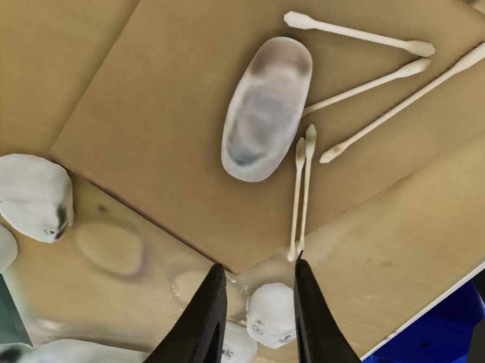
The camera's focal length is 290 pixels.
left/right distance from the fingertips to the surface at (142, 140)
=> Left by 0.060 m.
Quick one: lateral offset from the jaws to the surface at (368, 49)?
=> Right by 0.041 m.
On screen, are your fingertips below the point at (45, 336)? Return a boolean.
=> False.
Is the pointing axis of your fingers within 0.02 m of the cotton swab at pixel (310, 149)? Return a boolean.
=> False
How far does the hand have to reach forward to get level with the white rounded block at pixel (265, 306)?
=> Roughly 0.043 m.
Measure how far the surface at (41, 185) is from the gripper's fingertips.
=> Roughly 0.136 m.
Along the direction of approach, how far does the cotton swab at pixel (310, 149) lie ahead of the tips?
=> Roughly 0.052 m.
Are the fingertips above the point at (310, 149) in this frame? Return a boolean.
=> False.
